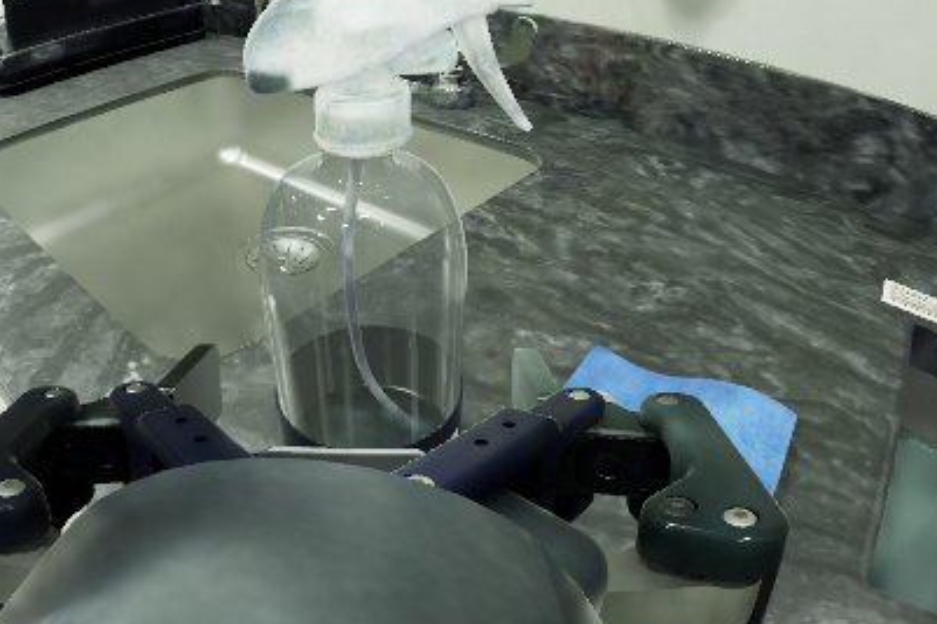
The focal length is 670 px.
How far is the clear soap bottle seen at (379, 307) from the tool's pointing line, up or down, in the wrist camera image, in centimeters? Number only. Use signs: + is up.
1.7
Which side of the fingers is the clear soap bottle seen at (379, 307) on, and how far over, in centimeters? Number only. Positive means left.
-0.4
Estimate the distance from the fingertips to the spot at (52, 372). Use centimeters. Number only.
24.2
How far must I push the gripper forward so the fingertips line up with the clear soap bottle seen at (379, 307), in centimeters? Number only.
0.9
